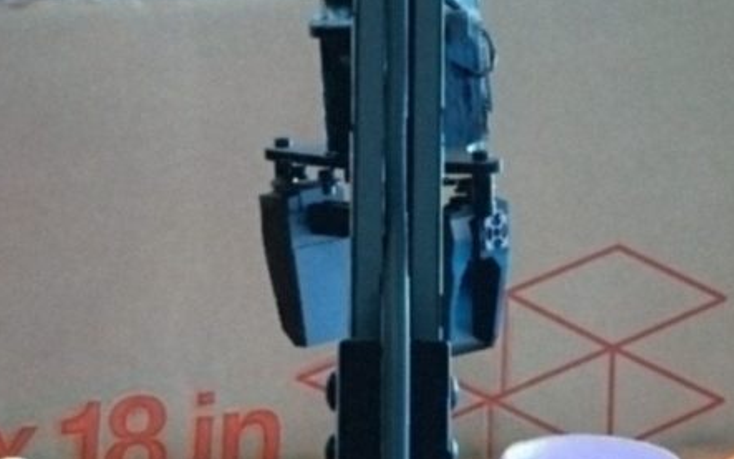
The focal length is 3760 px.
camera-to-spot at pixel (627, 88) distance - 1.33 m
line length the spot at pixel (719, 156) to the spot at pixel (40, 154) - 0.25 m
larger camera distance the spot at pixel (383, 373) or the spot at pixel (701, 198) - the spot at pixel (701, 198)
